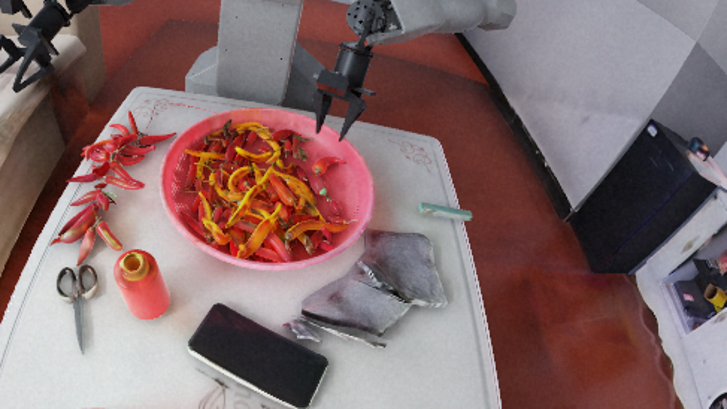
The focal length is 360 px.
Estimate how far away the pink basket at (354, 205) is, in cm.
59.9
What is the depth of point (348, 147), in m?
0.686
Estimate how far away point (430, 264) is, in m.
0.579
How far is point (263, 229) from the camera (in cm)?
50.3
